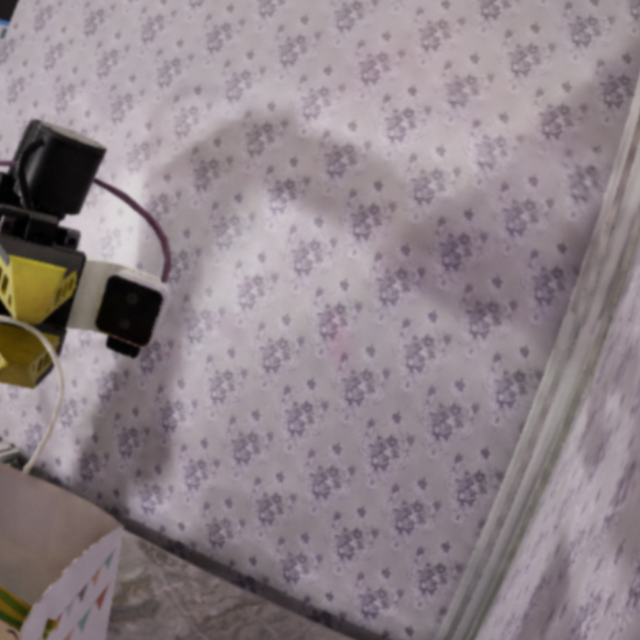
Looking at this photo, what's the depth of pixel 442,190?
A: 78.3 cm
B: 137.5 cm
A
How much distance lies between pixel 463,164 and pixel 270,89, point to point?
A: 273.3 cm
B: 27.3 cm
C: 126.8 cm
D: 58.9 cm
B
For pixel 26,75 and pixel 463,164, which is farther from the camera?
A: pixel 463,164
B: pixel 26,75
B
I'm trying to figure out if pixel 113,613 or pixel 493,295 is closer to the camera. Which?
A: pixel 493,295
B: pixel 113,613
B
